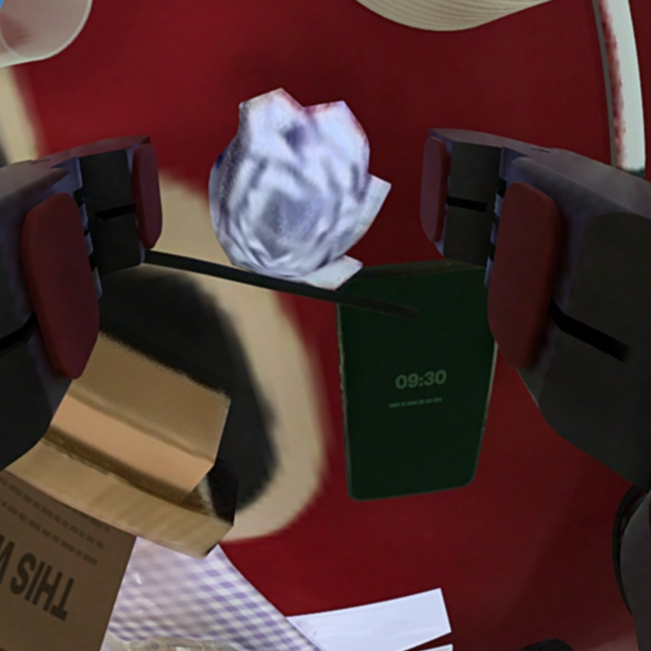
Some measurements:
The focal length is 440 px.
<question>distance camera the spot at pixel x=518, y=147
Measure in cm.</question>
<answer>approximately 10.4 cm</answer>
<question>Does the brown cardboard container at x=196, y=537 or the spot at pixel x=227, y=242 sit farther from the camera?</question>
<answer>the brown cardboard container at x=196, y=537</answer>
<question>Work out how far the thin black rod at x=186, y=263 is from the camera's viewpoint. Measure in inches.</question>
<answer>approximately 5.6 in</answer>
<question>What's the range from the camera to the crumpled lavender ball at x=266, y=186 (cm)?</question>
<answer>approximately 14.8 cm</answer>
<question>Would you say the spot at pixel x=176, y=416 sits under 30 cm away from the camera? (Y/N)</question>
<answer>Y</answer>
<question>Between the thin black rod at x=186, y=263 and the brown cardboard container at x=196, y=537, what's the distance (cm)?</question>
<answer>approximately 15.1 cm</answer>
